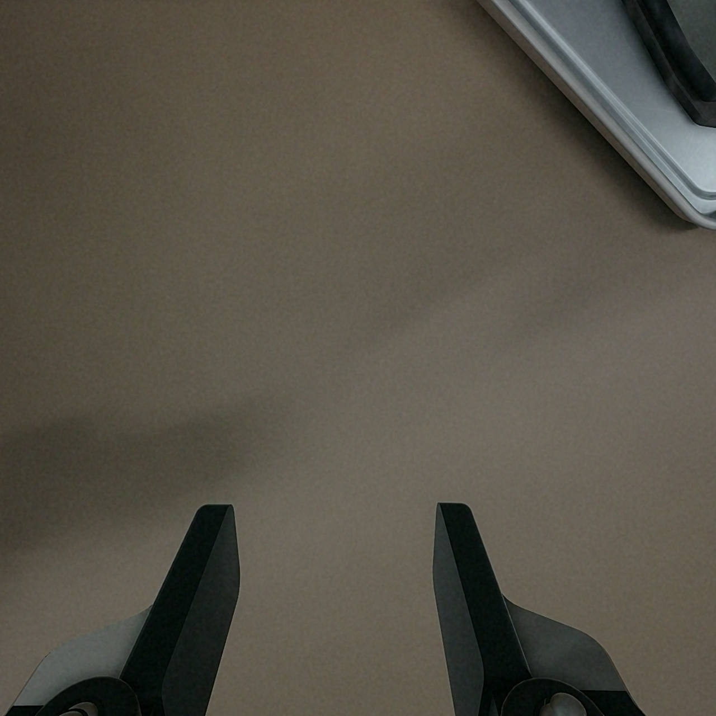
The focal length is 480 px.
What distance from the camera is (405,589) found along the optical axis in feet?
0.583

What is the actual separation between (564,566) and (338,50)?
0.640 ft

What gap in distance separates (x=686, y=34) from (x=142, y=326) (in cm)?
18.8

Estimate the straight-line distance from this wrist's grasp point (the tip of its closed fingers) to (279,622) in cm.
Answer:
10.4

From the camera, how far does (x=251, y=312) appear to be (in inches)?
6.40

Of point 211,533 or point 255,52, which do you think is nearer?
point 211,533

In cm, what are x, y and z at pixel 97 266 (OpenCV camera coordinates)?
(-8.7, -3.1, 16.0)

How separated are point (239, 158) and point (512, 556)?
0.169 meters

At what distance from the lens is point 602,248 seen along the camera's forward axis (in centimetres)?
16.1

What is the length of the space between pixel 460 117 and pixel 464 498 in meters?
0.130

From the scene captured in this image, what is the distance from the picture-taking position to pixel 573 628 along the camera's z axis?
0.070 m

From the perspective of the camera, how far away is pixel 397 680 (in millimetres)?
183

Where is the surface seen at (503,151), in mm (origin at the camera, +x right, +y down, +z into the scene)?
(48, -67, 157)

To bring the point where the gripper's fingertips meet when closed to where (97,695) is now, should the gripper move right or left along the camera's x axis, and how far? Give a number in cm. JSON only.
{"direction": "left", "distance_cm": 2.6}

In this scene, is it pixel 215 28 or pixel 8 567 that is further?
pixel 8 567

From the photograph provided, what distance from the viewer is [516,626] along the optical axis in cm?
7.0

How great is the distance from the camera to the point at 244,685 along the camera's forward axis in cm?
18.2

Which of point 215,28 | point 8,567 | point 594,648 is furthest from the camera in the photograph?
point 8,567

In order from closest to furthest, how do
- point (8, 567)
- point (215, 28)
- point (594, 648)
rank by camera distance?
1. point (594, 648)
2. point (215, 28)
3. point (8, 567)

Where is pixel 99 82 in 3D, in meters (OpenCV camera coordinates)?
(-0.082, -0.087, 0.152)

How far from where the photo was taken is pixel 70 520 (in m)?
0.172

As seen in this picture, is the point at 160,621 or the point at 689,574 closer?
the point at 160,621

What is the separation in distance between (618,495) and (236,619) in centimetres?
14.8

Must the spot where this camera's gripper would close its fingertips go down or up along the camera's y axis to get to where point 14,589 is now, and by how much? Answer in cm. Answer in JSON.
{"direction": "down", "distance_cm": 4.8}

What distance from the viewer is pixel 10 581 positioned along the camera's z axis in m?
0.175

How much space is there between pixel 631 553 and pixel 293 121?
7.62 inches

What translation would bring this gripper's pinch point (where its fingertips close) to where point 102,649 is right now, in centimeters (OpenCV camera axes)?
(-3.1, 0.3, -3.3)
